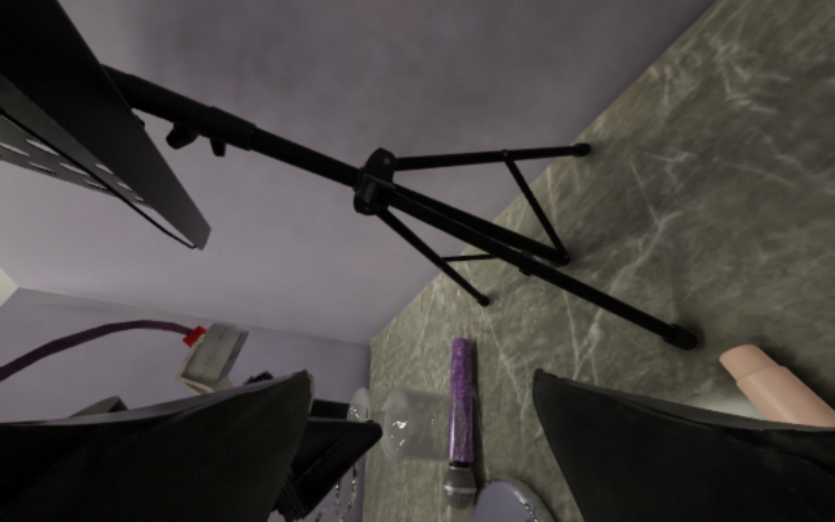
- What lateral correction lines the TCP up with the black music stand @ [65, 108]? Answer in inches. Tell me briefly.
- Probably 5.5 inches left.
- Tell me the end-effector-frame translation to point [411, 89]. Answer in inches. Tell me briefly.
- You'd move 0.4 inches left, 4.0 inches up and 14.1 inches forward.
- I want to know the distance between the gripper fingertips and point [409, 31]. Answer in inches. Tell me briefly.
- 14.5 inches from the fingertips.
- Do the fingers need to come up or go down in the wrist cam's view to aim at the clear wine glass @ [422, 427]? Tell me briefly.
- Go down.
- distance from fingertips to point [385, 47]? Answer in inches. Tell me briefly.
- roughly 14.6 inches
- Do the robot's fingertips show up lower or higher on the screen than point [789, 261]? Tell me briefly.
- The robot's fingertips are lower in the image.
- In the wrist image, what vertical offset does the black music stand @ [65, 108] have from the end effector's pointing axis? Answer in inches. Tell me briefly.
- Looks like 3.2 inches up.
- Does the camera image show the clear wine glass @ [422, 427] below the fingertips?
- Yes.
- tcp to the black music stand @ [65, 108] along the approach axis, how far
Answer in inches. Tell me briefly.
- Something like 2.0 inches.
